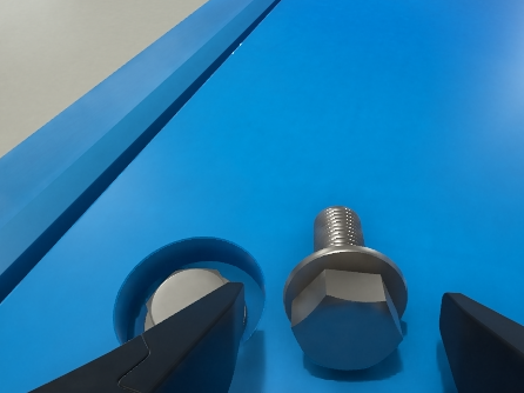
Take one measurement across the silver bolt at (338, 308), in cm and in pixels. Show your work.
Actual size ≈ 2.7 cm
Opposite edges: (322, 271), (365, 368)
Size in the image = √((365 - 322)² + (368 - 271)²) = 106 px
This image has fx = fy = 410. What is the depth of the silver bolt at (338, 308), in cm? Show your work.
Depth = focal length · actual size / size in the image = 410 · 2.7 / 106 = 10.4 cm
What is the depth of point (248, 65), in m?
0.24
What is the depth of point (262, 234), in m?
0.14
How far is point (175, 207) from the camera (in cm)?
15.5
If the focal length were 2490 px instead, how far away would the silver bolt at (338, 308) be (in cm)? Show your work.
Depth = focal length · actual size / size in the image = 2490 · 2.7 / 106 = 63.4 cm
